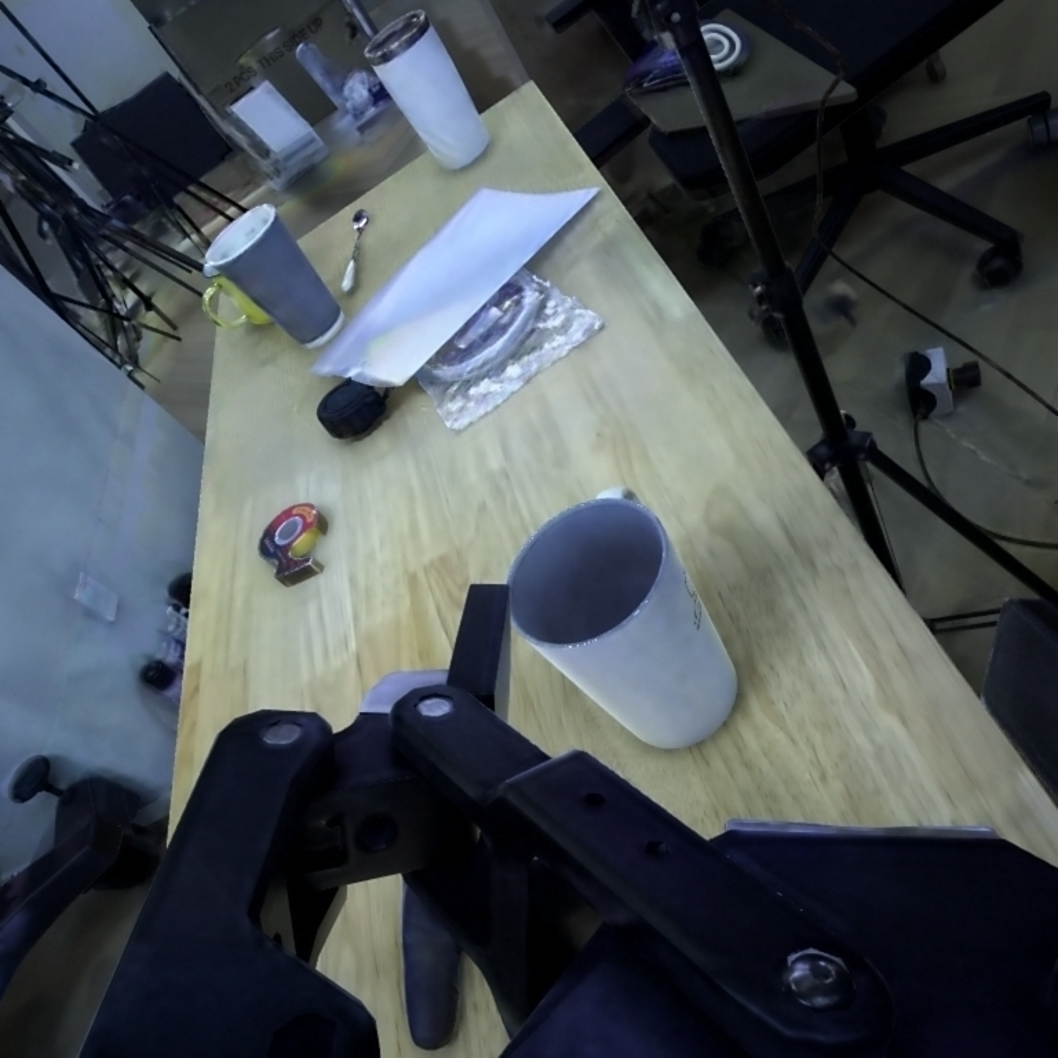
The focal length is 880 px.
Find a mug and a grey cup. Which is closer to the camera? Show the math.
Mug: at (568, 582), depth ≈ 46.2 cm
Grey cup: at (270, 254), depth ≈ 89.5 cm
Compare the depths: 46.2 < 89.5
Closer: mug
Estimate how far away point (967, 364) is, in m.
1.315
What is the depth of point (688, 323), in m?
0.690
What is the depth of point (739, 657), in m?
0.492
